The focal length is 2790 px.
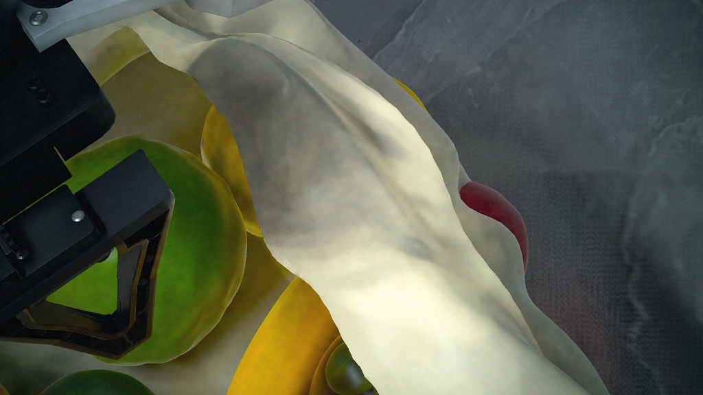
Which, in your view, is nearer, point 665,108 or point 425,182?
point 425,182

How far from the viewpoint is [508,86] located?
40.89 inches

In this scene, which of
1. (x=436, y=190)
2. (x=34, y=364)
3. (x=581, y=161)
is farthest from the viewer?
(x=581, y=161)

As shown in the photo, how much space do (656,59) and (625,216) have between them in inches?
3.02

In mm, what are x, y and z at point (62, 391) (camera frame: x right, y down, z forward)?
(-92, 62, 892)

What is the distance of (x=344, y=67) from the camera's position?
918mm

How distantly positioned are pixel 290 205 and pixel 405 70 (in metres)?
0.190

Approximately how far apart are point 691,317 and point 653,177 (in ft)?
0.207

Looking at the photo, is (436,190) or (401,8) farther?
(401,8)

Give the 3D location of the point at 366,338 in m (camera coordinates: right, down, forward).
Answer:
(0.005, 0.042, 0.834)

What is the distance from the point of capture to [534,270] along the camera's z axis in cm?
98.5

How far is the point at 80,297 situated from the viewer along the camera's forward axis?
3.014 feet

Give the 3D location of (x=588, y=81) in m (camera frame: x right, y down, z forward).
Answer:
(0.088, -0.043, 1.040)

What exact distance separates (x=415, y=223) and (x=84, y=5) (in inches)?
6.01

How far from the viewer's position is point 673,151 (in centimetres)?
101.9

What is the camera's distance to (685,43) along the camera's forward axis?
1052 mm

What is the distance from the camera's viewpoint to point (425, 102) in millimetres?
1034

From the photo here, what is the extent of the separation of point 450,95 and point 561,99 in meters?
0.041

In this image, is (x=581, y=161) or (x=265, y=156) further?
(x=581, y=161)

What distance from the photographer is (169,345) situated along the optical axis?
0.928 meters

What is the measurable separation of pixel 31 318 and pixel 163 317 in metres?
0.159

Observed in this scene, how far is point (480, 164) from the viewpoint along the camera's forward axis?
3.330ft

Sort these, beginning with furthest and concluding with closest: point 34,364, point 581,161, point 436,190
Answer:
point 581,161 > point 34,364 > point 436,190
